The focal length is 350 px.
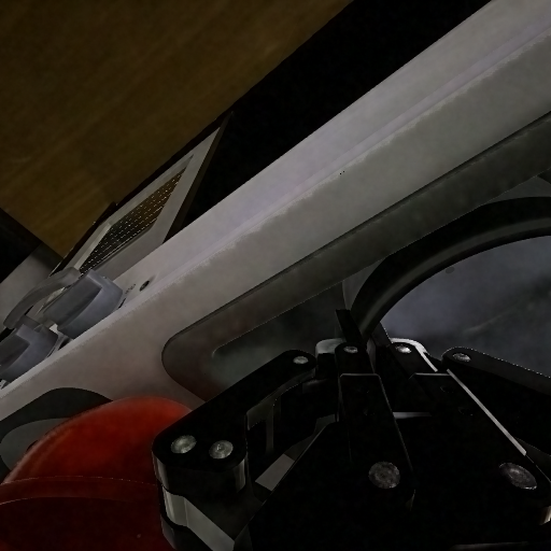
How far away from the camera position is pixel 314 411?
4.62 inches

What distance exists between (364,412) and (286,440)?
0.039 m

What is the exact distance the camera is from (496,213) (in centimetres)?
12.1

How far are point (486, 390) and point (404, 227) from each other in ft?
0.198

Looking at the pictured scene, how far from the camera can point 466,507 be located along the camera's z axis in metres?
0.066

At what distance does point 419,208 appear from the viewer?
103mm

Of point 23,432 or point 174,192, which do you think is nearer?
point 23,432

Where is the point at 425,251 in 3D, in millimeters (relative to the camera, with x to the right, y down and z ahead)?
(54, -9, 126)

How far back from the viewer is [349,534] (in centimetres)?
6.2

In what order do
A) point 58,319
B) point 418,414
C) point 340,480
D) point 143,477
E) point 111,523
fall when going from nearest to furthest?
point 340,480 → point 418,414 → point 143,477 → point 111,523 → point 58,319

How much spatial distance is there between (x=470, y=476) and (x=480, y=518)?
0.034 feet

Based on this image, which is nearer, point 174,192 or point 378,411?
point 378,411

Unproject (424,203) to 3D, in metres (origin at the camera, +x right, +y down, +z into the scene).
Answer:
(0.043, -0.021, 0.102)

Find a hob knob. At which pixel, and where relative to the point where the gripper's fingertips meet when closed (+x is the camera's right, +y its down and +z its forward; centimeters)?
[86,292], offset (-14.4, -1.6, 3.3)

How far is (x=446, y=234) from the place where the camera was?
12.5 centimetres

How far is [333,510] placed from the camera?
0.217 ft

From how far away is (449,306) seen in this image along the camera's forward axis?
0.688ft

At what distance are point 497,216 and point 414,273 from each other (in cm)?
3.3
